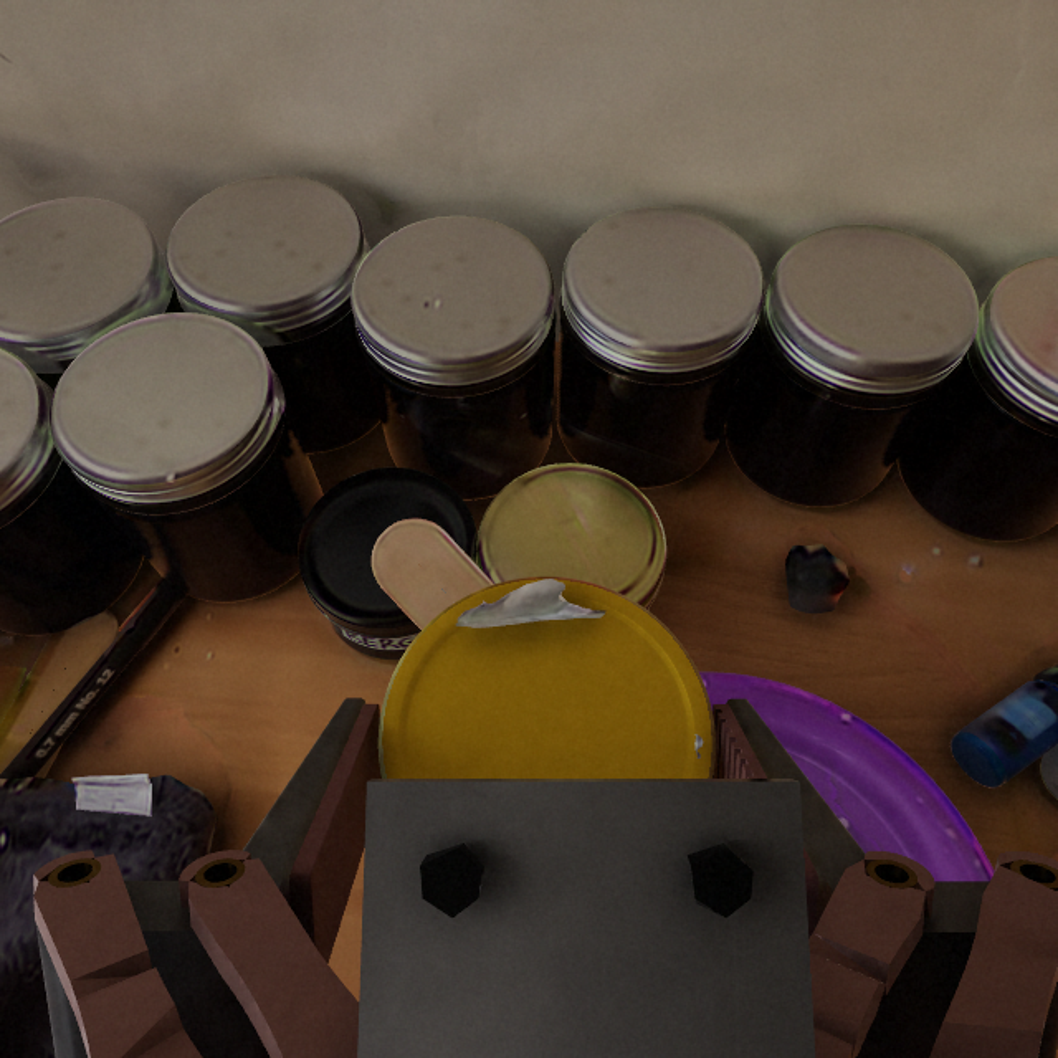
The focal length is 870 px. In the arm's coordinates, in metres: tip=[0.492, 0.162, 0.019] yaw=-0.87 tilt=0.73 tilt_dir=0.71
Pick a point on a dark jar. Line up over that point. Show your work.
Dark jar: at (807, 442)
Where the gripper would land: (544, 753)
Error right in the picture ≈ 0.104 m
Error up in the picture ≈ 0.141 m
Picture right, in the arm's axes = (cos(yaw), sin(yaw)) = (cos(-0.87), sin(-0.87)) = (0.645, -0.764)
Picture up, in the arm's axes = (-sin(yaw), cos(yaw)) = (0.764, 0.645)
Move = error right * picture right + error up * picture up = 0.104 * (0.645, -0.764) + 0.141 * (0.764, 0.645) = (0.175, 0.011) m
New position = tip + move = (0.492, 0.162) + (0.175, 0.011) = (0.667, 0.173) m
Distance to move = sqrt(0.175^2 + 0.011^2) = 0.175 m
Already lined up (within 0.02 m)? 0.175 >= 0.02, so no
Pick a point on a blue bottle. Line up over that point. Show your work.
Blue bottle: at (991, 756)
Where the gripper would land: (544, 753)
Error right in the picture ≈ 0.157 m
Error up in the picture ≈ 0.026 m
Picture right, in the arm's axes = (cos(yaw), sin(yaw)) = (cos(-0.87), sin(-0.87)) = (0.645, -0.764)
Picture up, in the arm's axes = (-sin(yaw), cos(yaw)) = (0.764, 0.645)
Move = error right * picture right + error up * picture up = 0.157 * (0.645, -0.764) + 0.026 * (0.764, 0.645) = (0.121, -0.103) m
New position = tip + move = (0.492, 0.162) + (0.121, -0.103) = (0.613, 0.059) m
Distance to move = sqrt(0.121^2 + (-0.103)^2) = 0.159 m
Already lined up (within 0.02 m)? 0.159 >= 0.02, so no
